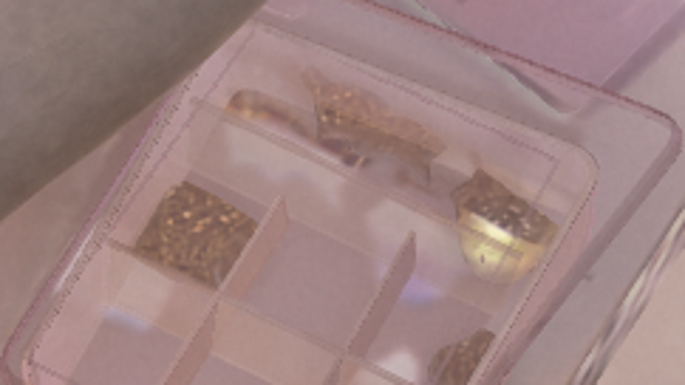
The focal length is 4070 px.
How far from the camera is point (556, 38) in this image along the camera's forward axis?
116.0 cm

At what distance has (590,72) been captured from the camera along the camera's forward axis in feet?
3.784

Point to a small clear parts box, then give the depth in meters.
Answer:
(208, 355), 1.080 meters

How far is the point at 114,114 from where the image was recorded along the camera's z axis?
816 millimetres

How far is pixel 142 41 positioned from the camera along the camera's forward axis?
803mm

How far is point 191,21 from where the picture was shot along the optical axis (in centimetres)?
80.9

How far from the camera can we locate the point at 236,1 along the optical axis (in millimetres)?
816

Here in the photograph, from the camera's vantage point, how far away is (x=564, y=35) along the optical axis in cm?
116.1
